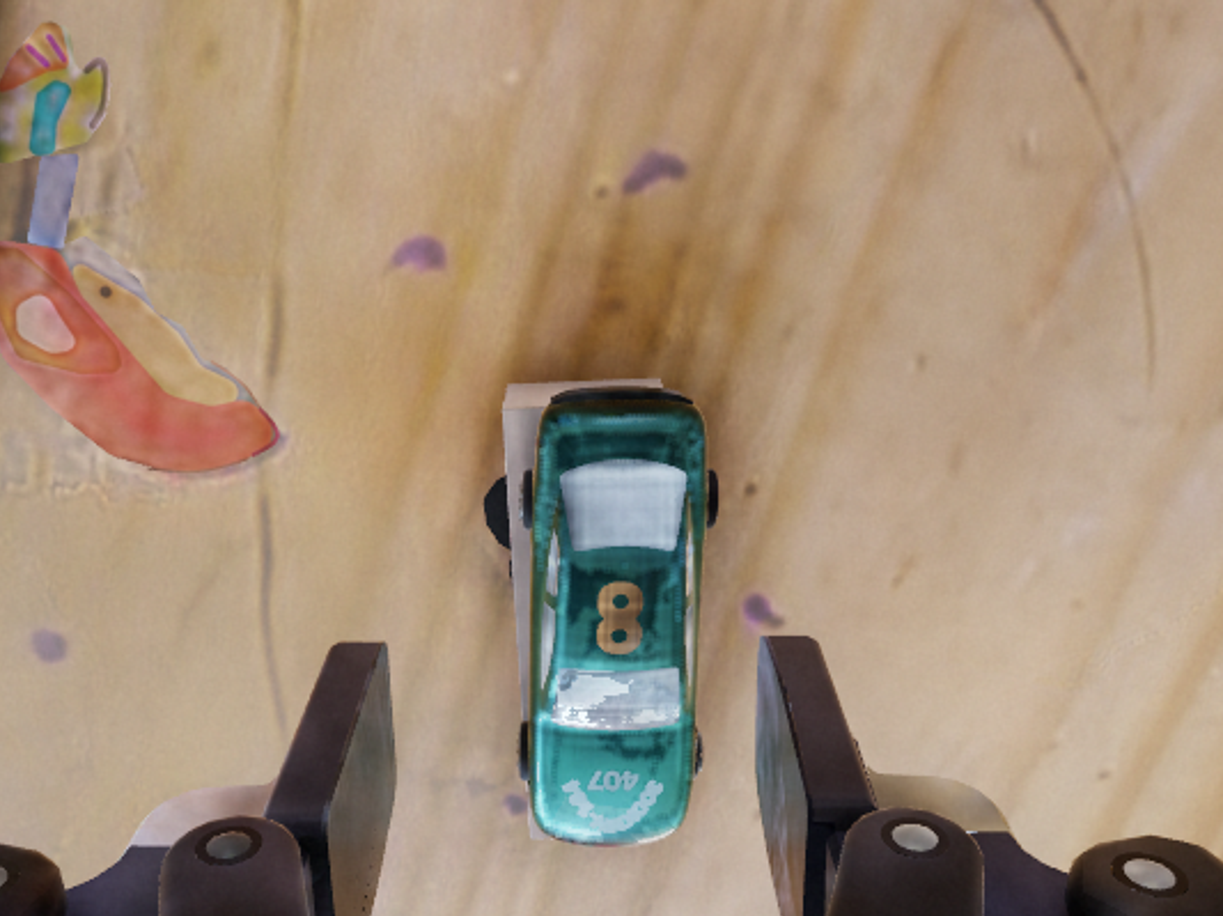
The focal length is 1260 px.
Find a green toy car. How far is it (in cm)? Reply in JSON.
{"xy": [600, 469], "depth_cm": 17.7}
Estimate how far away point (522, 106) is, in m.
0.189
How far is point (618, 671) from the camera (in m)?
0.179
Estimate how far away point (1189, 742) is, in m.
0.223
